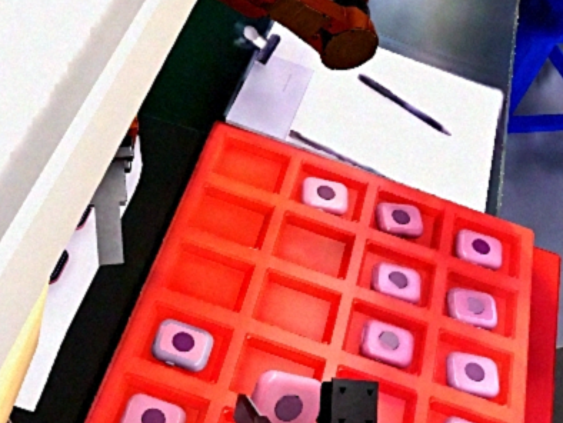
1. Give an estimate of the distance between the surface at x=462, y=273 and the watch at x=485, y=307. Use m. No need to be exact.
0.04 m
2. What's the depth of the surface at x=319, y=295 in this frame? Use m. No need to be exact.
0.76 m
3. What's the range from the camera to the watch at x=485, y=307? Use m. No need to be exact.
0.79 m
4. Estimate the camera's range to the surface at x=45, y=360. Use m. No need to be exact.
0.68 m
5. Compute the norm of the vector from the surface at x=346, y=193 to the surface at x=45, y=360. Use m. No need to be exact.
0.32 m
